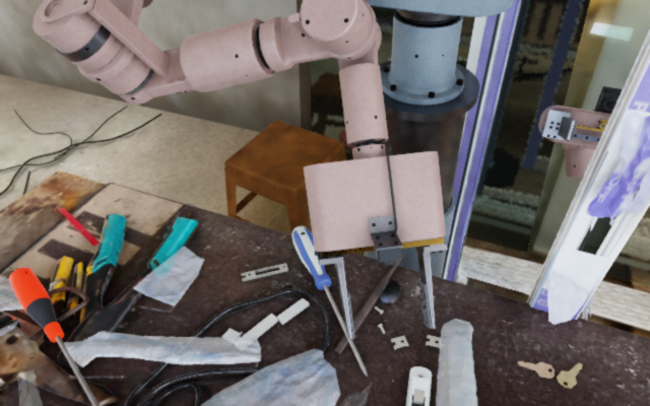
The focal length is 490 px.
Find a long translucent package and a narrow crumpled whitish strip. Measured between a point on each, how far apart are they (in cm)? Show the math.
Long translucent package: pixel (454, 353), depth ≈ 61.1 cm
Narrow crumpled whitish strip: pixel (167, 353), depth ≈ 61.3 cm
Difference across the image ≈ 36.0 cm
Depth difference = 61.3 - 61.1 = 0.2 cm
Straight-line distance = √(difference across the image² + depth difference²) = √(36.0² + 0.2²) = 36.0 cm
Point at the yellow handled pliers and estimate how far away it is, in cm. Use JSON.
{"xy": [56, 281], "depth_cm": 72.7}
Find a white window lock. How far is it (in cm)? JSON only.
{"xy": [416, 383], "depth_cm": 58.7}
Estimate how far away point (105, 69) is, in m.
0.548
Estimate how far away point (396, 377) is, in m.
0.612
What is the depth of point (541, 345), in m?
0.636
